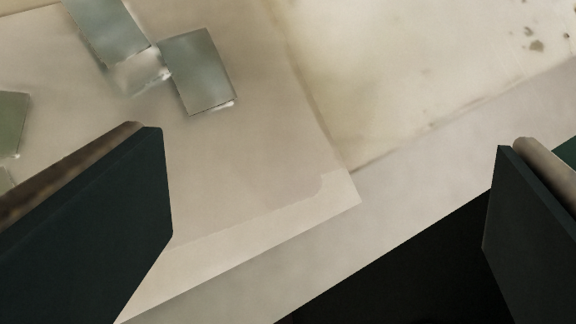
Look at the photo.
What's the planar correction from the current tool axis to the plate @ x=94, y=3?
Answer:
96 millimetres left and 24 millimetres up.
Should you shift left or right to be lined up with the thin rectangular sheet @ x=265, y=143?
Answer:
My answer: left.
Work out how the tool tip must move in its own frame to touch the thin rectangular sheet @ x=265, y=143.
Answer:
It's 31 millimetres left, 31 millimetres down and 102 millimetres forward in the gripper's frame.
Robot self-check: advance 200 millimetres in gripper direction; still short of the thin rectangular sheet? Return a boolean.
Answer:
false
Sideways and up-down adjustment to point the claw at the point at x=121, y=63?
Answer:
Jog 86 millimetres left and 2 millimetres up.
